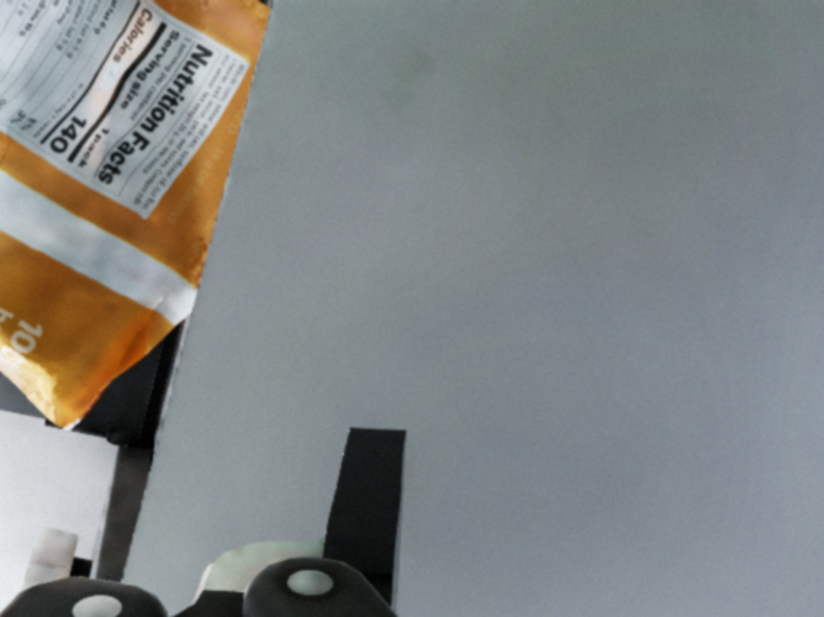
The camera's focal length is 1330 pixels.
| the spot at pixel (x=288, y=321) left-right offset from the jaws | left 2.0 in |
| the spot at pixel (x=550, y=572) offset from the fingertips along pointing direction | 2.2 in |
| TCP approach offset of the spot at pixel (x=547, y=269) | 2.5 in |
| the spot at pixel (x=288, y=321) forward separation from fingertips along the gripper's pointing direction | 2.3 in |
